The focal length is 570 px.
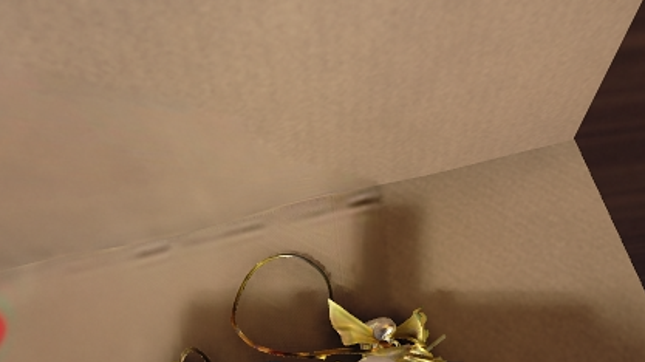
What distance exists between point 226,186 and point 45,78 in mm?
87

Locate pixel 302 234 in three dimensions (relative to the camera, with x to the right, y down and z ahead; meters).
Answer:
(-0.009, 0.025, 0.269)

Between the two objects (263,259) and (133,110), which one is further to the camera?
(263,259)

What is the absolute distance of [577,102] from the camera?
269 millimetres

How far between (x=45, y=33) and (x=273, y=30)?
0.222 ft

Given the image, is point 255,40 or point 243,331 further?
point 243,331

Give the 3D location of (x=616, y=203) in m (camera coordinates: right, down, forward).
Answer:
(0.288, 0.022, 0.540)

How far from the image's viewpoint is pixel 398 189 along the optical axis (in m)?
0.281

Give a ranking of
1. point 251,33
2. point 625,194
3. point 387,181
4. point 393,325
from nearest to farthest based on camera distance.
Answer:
1. point 251,33
2. point 393,325
3. point 387,181
4. point 625,194

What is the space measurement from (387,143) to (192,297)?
110 millimetres

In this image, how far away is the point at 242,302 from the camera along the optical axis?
9.87 inches

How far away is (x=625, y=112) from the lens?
42.7 centimetres

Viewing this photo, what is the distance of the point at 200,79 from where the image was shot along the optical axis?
0.202 meters

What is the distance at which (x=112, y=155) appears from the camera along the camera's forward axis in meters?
0.222

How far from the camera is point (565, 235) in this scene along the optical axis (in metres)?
0.261

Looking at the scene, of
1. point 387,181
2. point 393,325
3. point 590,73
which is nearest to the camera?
point 393,325

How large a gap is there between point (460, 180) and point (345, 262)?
74mm

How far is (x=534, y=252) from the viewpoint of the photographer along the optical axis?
0.257 m

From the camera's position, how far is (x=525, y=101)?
0.844 ft

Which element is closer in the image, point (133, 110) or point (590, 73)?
point (133, 110)

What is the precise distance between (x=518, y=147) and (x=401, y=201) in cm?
6.9

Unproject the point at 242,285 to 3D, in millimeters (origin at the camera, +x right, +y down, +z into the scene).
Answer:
(-35, 46, 250)

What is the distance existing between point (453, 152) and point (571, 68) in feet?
0.213
